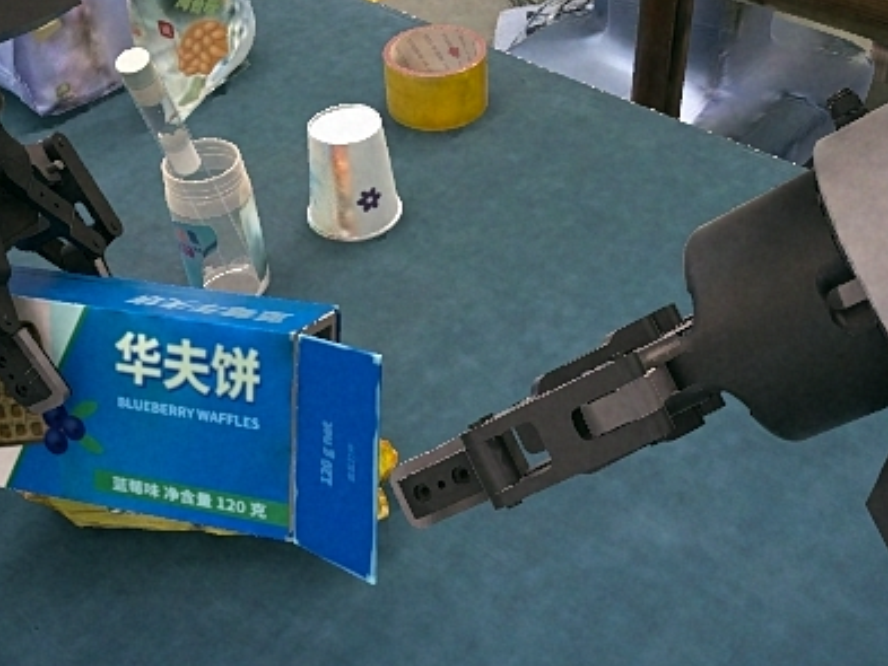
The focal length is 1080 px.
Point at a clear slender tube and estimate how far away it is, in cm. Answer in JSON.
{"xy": [150, 98], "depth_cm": 63.8}
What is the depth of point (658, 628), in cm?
57.3
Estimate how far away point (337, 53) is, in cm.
105.1
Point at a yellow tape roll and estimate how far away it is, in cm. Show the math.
Position in the image: (437, 93)
Endpoints: (384, 77), (487, 77)
Apparent size = 487 - 384 = 103 px
Physical size ~ 8.9 cm
Distance from the camera = focal length * physical size / apparent size = 1080 * 8.9 / 103 = 93.3 cm
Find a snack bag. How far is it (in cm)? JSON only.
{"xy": [204, 16], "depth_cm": 95.6}
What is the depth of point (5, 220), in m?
0.488
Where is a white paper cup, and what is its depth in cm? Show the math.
Position in the image: (355, 136)
Endpoints: (354, 104), (354, 241)
Apparent size = 241 - 104 = 137 px
Physical size ~ 10.4 cm
Distance from the camera = focal length * physical size / apparent size = 1080 * 10.4 / 137 = 82.0 cm
